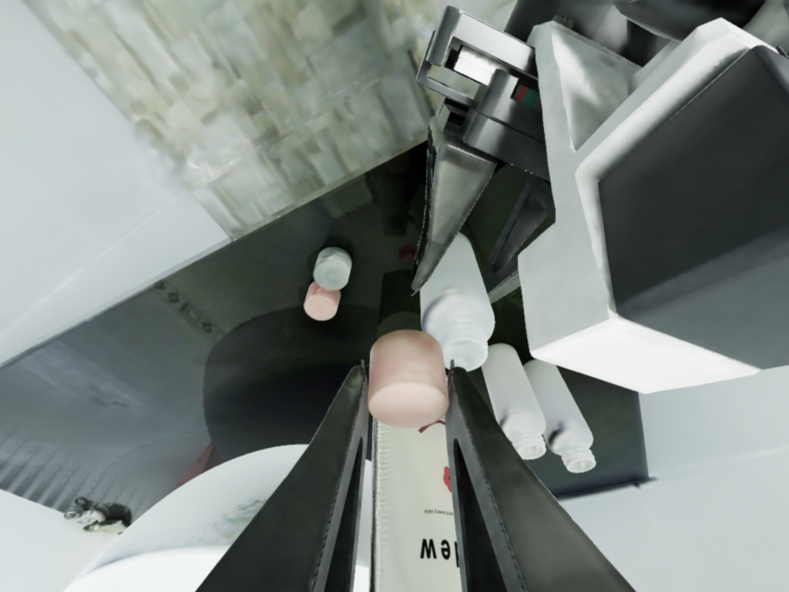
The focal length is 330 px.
gripper axis vs the grey cap seen at (x=327, y=273): inside 1 inch? Write 1 for yes and 0 for no.
0

If the end effector travels 10 inches straight along where it's pointed, does it stop short of the grey cap seen at (x=327, y=273)? Write 1 for yes and 0 for no.
0

